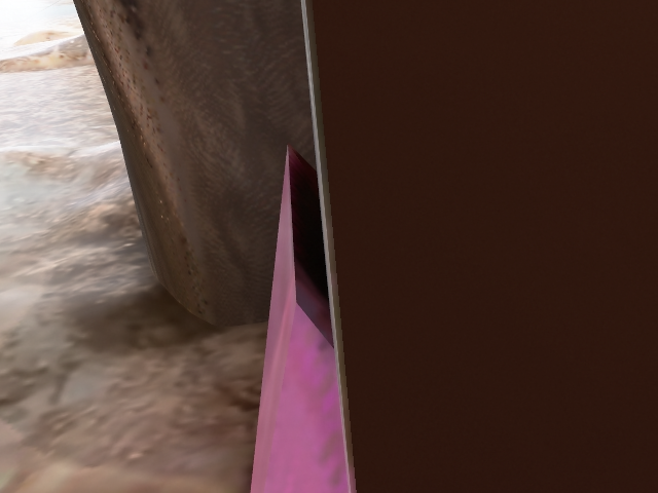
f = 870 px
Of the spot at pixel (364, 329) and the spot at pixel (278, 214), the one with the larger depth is the spot at pixel (278, 214).
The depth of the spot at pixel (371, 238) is 21 cm.
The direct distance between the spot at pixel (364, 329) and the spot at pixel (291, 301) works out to 8 cm.
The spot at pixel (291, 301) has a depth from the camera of 30 cm.
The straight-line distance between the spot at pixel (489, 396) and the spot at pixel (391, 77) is 8 cm.
